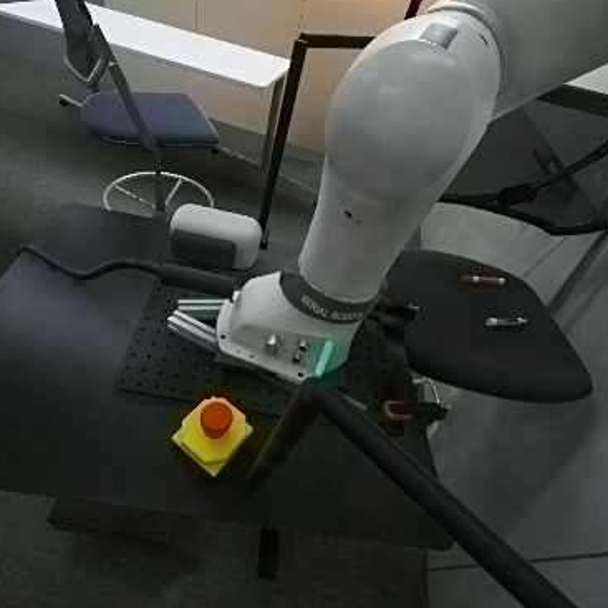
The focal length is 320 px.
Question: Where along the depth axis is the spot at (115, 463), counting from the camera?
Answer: approximately 13.6 in

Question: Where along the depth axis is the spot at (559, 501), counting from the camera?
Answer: approximately 33.7 in

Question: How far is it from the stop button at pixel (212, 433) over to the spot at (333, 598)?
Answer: approximately 41.2 in

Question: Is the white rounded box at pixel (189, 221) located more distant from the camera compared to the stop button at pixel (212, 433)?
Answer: yes

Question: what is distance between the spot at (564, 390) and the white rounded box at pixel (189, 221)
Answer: approximately 35.4 in

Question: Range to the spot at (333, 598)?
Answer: approximately 37.4 in

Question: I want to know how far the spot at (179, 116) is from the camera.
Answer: approximately 54.7 in

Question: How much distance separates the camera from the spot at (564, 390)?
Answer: approximately 32.9 in

